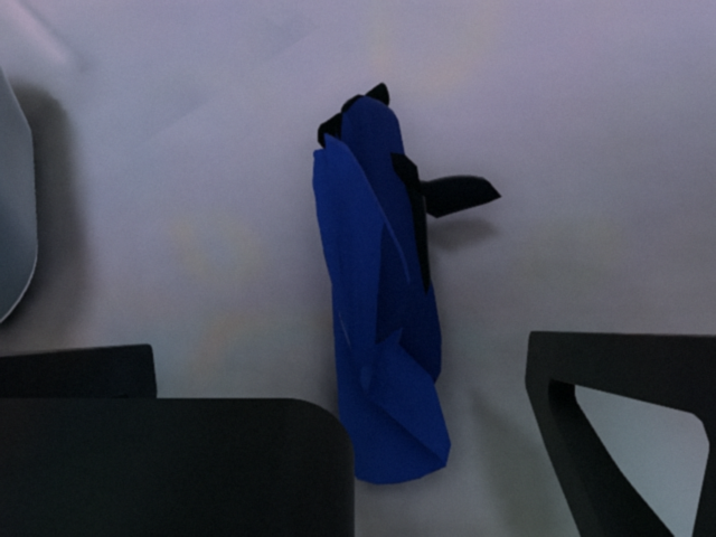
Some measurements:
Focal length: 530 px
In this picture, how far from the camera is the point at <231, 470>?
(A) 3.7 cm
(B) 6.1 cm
A
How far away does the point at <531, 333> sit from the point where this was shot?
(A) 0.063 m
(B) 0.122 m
B
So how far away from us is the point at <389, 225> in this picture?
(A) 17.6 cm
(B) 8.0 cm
A
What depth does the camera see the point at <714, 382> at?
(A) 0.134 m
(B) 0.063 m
B
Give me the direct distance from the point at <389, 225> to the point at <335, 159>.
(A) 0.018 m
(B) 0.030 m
B
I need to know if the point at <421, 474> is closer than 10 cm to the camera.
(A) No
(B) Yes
A
